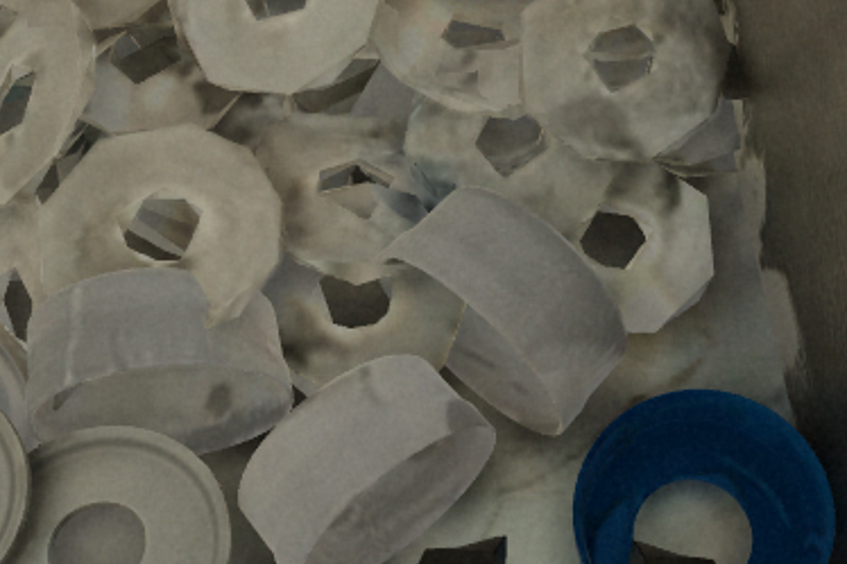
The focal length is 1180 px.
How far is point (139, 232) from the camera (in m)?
0.312
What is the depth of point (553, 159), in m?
0.295
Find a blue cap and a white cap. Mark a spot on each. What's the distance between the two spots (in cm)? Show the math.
Blue cap: pixel (626, 463), depth ≈ 29.8 cm
White cap: pixel (501, 266), depth ≈ 25.3 cm
Gap across the image ≈ 5.3 cm
Depth gap = 29.8 - 25.3 = 4.5 cm
Distance = sqrt(gap across the image^2 + depth gap^2) = sqrt(5.3^2 + 4.5^2) = 7.0 cm
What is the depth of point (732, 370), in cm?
31.0
